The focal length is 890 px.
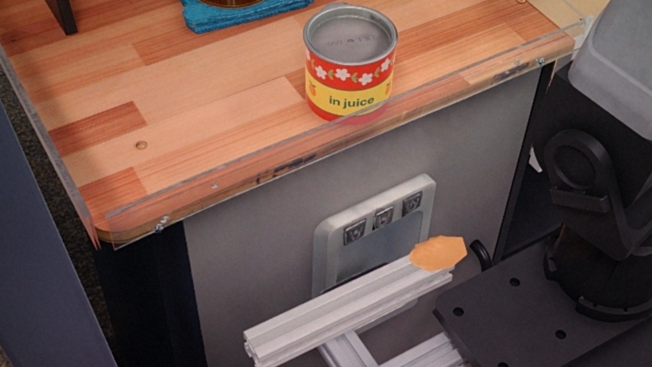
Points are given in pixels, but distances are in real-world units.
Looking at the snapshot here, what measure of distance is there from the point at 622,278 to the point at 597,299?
2.5 centimetres

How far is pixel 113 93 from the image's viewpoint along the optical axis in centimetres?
64.3

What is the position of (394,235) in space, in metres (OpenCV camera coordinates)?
(0.063, 0.048, 0.824)

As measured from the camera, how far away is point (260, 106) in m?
0.64

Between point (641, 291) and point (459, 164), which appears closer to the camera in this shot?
point (641, 291)

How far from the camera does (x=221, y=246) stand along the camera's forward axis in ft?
2.16

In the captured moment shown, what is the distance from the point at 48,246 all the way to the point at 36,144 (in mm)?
1034

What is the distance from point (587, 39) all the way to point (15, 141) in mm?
249

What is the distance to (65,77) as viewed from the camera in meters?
0.65

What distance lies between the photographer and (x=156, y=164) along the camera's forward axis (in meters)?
0.60

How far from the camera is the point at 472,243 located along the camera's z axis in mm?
868

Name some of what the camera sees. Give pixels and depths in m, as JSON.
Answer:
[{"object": "blue cloth", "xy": [201, 19], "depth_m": 0.686}]

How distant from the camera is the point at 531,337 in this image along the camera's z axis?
488 millimetres

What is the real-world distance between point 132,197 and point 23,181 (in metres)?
0.25

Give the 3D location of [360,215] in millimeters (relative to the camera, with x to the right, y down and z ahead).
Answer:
(27, 26, 707)

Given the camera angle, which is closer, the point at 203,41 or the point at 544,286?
the point at 544,286

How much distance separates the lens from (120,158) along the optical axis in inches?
23.67

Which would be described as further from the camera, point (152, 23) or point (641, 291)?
point (152, 23)
